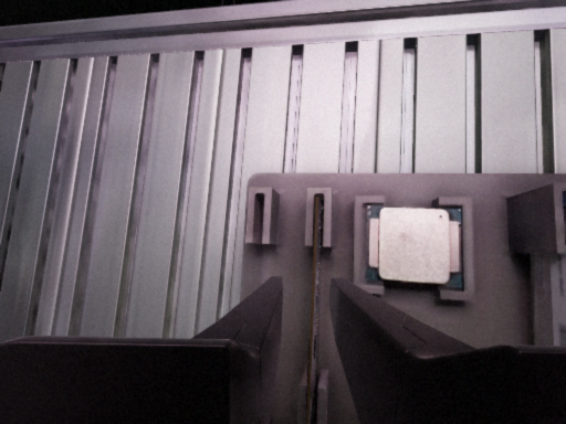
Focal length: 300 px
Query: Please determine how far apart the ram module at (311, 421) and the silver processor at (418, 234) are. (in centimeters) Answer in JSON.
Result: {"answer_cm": 11.9}
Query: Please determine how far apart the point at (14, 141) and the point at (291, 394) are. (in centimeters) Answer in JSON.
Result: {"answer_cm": 31.0}
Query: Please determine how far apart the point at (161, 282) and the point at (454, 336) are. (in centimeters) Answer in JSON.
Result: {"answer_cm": 19.7}
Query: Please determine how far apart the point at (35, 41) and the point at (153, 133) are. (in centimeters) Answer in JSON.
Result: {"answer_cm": 17.6}
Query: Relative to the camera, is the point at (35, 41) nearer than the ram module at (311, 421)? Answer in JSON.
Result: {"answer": false}
